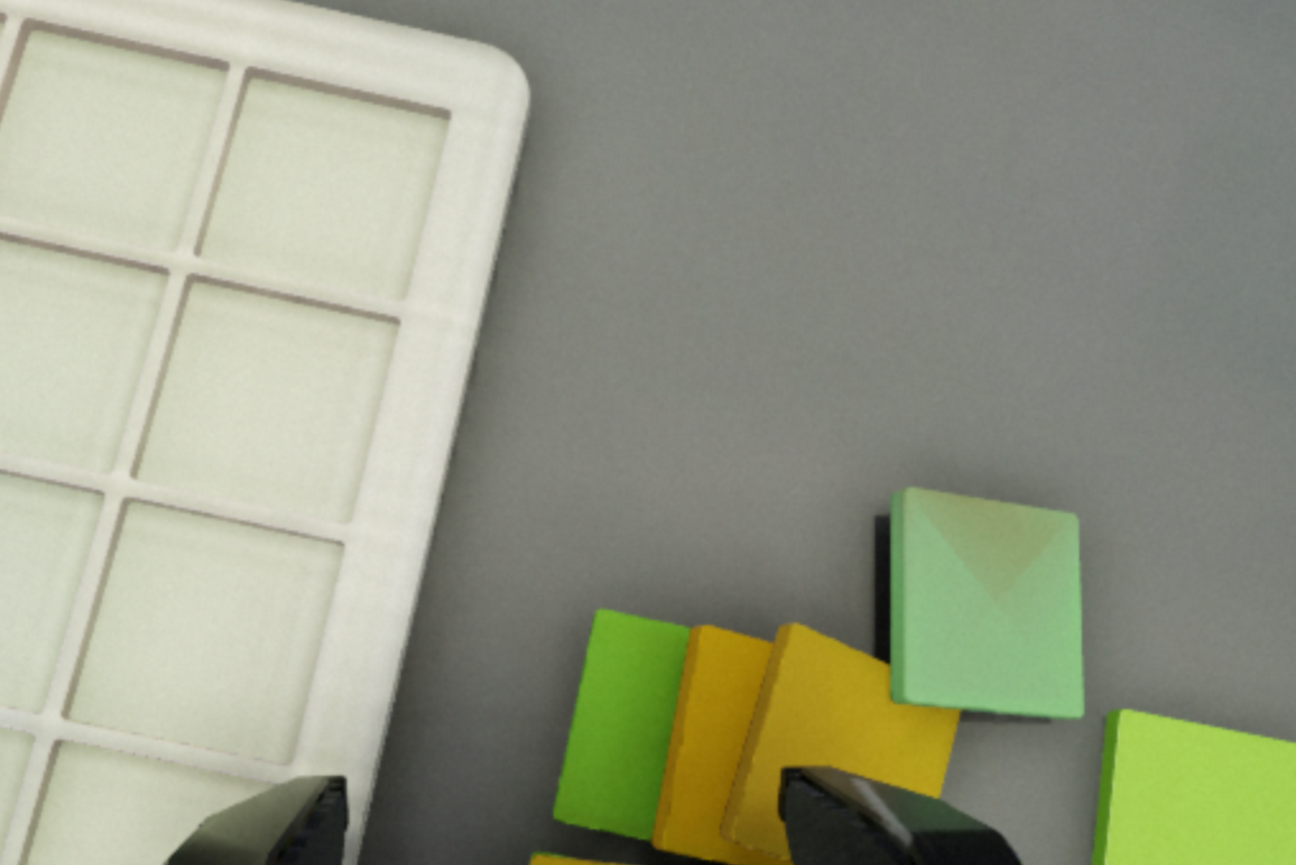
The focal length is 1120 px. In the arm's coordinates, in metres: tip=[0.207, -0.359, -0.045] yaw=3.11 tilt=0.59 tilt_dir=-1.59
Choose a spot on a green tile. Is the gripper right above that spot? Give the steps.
Green tile: at (1021, 641)
Going straight down, the gripper lands at: (557, 799)
Error right in the picture ≈ 0.057 m
Error up in the picture ≈ 0.021 m
Picture right, in the arm's axes = (cos(yaw), sin(yaw)) = (cos(3.11), sin(3.11)) = (-1.000, 0.032)
Picture up, in the arm's axes = (-sin(yaw), cos(yaw)) = (-0.032, -1.000)
Move = error right * picture right + error up * picture up = 0.057 * (-1.000, 0.032) + 0.021 * (-0.032, -1.000) = (-0.058, -0.019) m
New position = tip + move = (0.207, -0.359) + (-0.058, -0.019) = (0.149, -0.378) m
Distance to move = sqrt((-0.058)^2 + (-0.019)^2) = 0.061 m
Lined up (within 0.02 m)? 0.061 >= 0.02, so no
